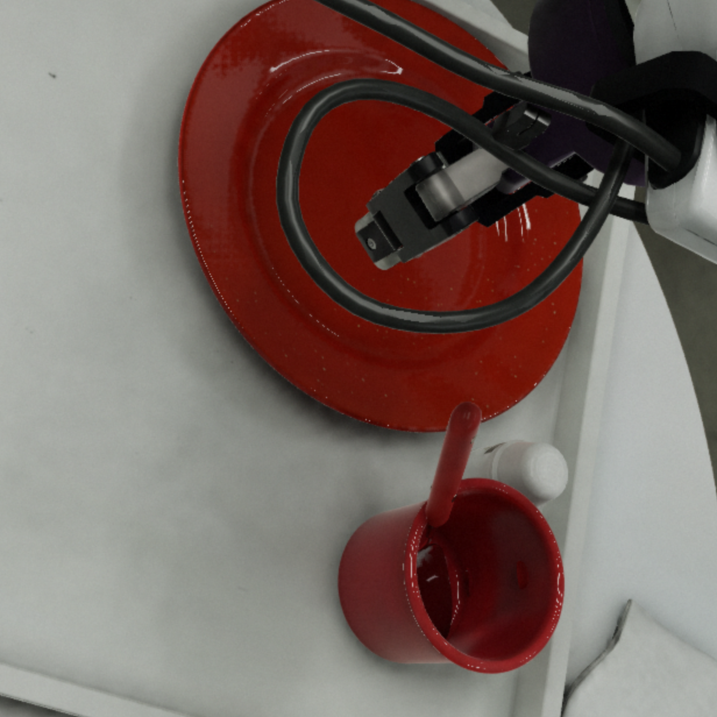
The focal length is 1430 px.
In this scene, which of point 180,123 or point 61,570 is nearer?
point 61,570

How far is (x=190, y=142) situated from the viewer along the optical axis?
0.724 m

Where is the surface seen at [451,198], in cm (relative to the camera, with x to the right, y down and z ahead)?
(2.8, -4.8, 43.2)

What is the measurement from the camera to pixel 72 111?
0.718 meters

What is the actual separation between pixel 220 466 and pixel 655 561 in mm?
288

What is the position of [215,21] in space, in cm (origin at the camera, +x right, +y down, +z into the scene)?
(-7.8, -18.4, 77.7)

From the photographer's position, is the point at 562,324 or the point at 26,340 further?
the point at 562,324

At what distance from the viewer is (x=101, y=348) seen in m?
0.696

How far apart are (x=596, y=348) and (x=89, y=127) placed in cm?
31.4

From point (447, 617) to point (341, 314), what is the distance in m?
0.169

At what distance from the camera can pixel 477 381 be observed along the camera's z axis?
785 mm

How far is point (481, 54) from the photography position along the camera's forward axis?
2.759ft

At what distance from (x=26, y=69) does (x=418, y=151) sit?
0.761ft

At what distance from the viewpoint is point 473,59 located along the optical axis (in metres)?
0.342

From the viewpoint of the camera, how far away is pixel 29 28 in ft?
2.351

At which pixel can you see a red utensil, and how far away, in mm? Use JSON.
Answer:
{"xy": [431, 580], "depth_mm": 745}

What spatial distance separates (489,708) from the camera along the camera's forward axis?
2.505ft

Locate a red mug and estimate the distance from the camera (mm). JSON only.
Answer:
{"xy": [490, 570], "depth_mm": 747}
